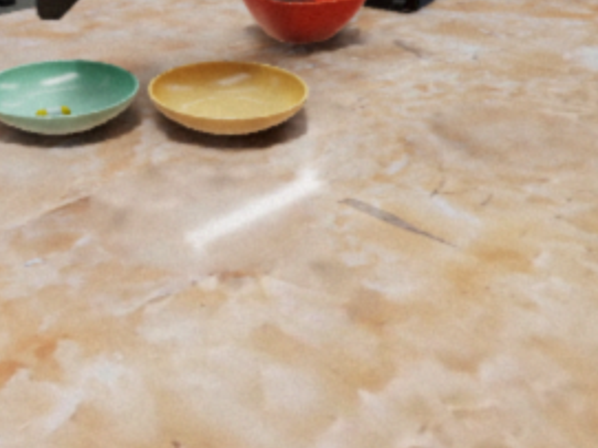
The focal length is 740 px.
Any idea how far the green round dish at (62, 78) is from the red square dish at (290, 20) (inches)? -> 7.2 in
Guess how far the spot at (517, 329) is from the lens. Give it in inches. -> 12.0 in.
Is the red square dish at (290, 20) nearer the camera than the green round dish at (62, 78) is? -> No
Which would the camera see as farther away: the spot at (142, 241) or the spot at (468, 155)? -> The more distant is the spot at (468, 155).
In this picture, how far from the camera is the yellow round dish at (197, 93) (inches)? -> About 19.1 in.
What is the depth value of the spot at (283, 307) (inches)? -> Its depth is about 12.0 in.
